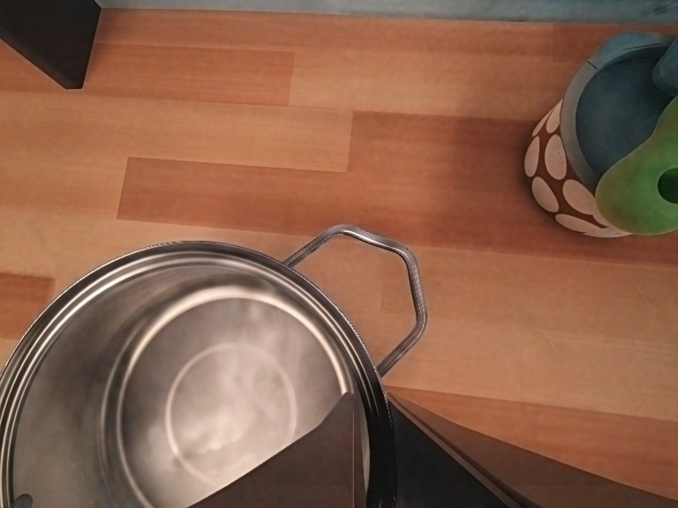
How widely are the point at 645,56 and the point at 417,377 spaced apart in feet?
0.469

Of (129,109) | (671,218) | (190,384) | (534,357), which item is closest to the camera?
(671,218)

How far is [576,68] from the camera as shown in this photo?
14.2 centimetres

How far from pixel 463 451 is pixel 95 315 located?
0.095 metres

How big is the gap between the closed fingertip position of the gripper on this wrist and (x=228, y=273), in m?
0.057

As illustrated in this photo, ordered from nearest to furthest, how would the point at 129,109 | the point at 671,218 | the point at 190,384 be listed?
the point at 671,218 → the point at 190,384 → the point at 129,109

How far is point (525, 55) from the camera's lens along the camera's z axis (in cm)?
14.5

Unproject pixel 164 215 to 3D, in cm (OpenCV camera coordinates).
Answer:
(-7.9, -1.7, 14.6)

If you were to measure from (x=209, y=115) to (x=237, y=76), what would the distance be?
0.023 metres

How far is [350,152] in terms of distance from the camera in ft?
0.473

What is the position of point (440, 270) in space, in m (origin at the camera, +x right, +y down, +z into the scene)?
(0.043, 0.007, 0.135)

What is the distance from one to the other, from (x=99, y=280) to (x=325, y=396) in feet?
0.230

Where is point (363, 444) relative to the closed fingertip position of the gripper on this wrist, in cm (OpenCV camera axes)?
(0.0, 1.3, 0.4)

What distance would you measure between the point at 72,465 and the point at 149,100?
14.8 cm

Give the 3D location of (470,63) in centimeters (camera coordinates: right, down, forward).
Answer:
(5.9, -8.6, 14.6)

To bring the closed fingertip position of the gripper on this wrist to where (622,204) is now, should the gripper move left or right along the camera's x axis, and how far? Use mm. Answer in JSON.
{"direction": "right", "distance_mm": 69}

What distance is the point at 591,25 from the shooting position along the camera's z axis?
14.4 cm

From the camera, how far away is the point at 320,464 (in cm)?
3.4

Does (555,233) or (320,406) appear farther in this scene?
(555,233)

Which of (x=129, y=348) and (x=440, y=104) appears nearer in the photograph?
(x=129, y=348)

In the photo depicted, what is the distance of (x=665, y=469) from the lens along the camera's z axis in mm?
120

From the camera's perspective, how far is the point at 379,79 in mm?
148

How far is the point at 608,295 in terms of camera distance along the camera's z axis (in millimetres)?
129

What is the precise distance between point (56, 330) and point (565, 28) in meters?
0.221

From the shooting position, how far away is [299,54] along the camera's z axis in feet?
0.499

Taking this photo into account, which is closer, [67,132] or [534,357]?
[534,357]

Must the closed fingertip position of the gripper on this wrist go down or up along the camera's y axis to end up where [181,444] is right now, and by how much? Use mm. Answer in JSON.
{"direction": "down", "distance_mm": 18}
